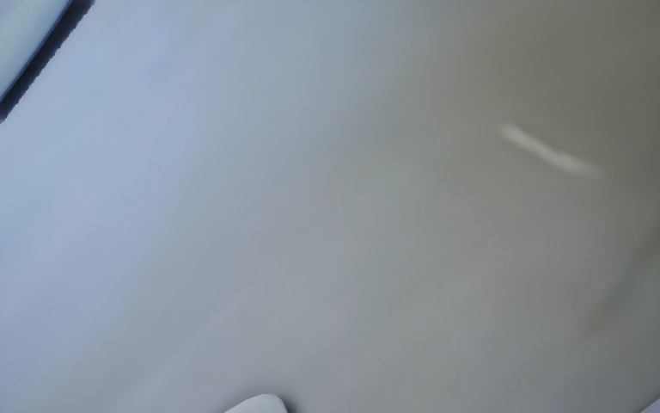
What depth would a depth sensor at the camera report for the point at 264,395 (centimeters)? Tell me briefly.
=> About 24.0 centimeters.
The point at 49,13: less than 20 centimeters from camera? Yes or no?
=> No.
dist the point at 264,395 to the point at 23,0 (centimeters)? Tell me briefly.
=> Straight line: 18.5 centimeters.
